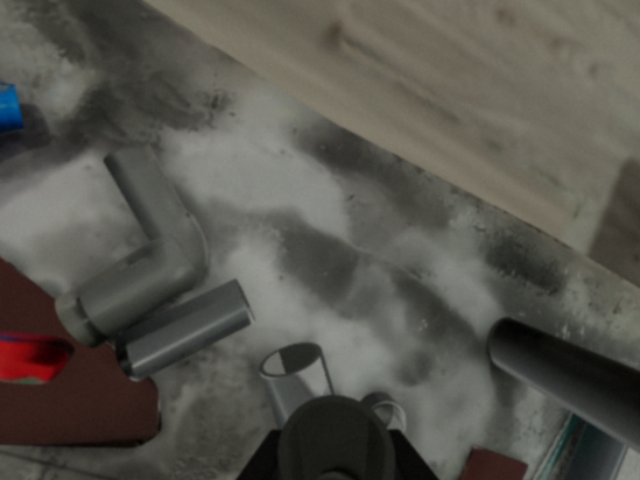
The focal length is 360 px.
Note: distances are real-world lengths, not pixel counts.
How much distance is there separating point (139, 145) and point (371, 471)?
161 millimetres

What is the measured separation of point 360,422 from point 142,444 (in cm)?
13.0

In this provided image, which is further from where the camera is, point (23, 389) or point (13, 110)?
point (23, 389)

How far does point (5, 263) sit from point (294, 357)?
144 millimetres

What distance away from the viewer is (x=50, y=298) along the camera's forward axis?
0.562 ft

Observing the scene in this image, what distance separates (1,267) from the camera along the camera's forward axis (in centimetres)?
16.5

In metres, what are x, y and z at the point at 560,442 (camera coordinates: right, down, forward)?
(0.170, 0.142, 0.257)

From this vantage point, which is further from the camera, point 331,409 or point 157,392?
point 157,392

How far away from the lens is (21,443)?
0.173m

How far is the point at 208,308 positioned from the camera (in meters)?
0.168

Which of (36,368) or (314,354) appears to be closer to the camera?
(36,368)

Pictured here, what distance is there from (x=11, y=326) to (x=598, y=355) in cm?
27.9

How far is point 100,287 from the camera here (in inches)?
6.05

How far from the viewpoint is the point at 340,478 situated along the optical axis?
0.150 m

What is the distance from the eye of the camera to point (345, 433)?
0.129m

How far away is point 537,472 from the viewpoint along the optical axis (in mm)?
254

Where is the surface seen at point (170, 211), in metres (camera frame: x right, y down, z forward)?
(-0.067, -0.013, 0.164)
